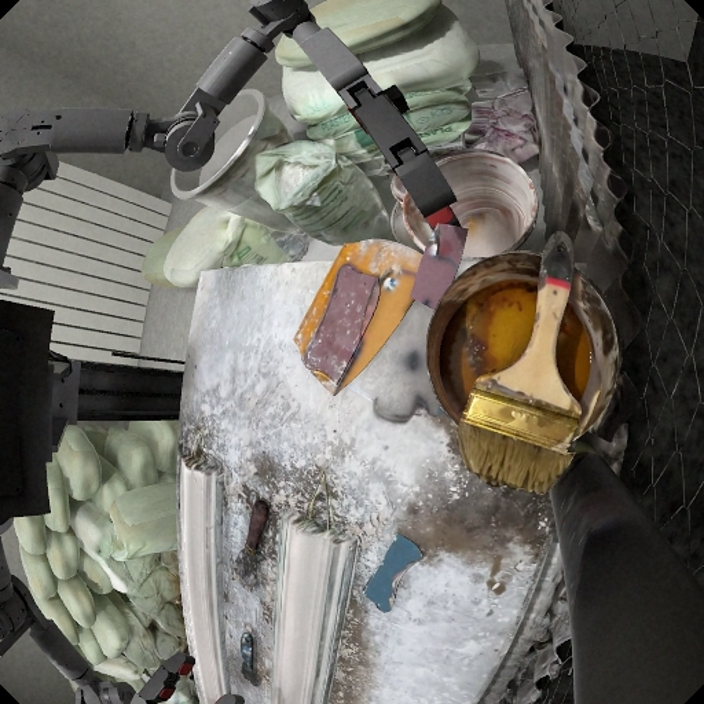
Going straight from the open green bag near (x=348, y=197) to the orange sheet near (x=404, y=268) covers 74.9 cm.
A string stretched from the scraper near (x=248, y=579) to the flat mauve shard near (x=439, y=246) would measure 59.5 cm.
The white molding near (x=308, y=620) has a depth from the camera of 38.2 cm.
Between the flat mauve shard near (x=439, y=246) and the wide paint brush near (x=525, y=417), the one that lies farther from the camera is the flat mauve shard.
